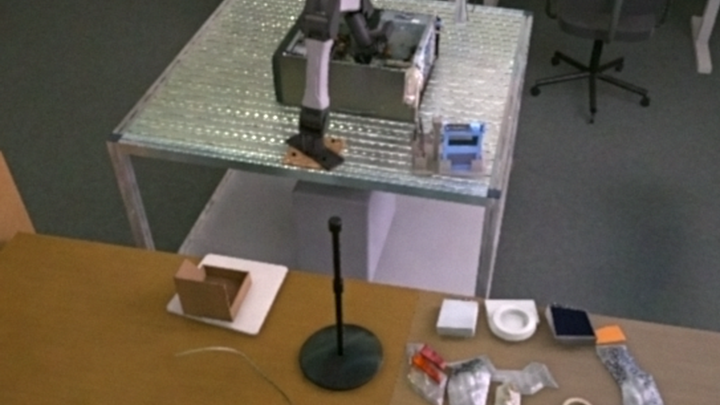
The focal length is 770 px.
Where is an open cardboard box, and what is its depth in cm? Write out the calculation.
Pixel: (214, 298)
Edge pixels: (175, 285), (245, 298)
Size in pixels = √((245 - 175)² + (298 - 285)²) = 71 px
Actual size ≈ 17.9 cm
Distance = focal length × actual size / size in pixels = 770 × 17.9 / 71 = 194.1 cm
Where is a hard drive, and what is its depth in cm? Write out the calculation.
Pixel: (459, 142)
Edge pixels: (442, 145), (481, 145)
Size in pixels = 481 - 442 = 39 px
Actual size ≈ 11.2 cm
Distance = focal length × actual size / size in pixels = 770 × 11.2 / 39 = 221.1 cm
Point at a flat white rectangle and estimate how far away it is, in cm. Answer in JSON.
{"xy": [251, 316], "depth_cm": 193.8}
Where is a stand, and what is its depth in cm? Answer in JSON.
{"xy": [357, 355], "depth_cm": 184.8}
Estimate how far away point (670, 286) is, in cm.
316.9
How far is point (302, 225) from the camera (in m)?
2.706
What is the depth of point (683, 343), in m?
1.945
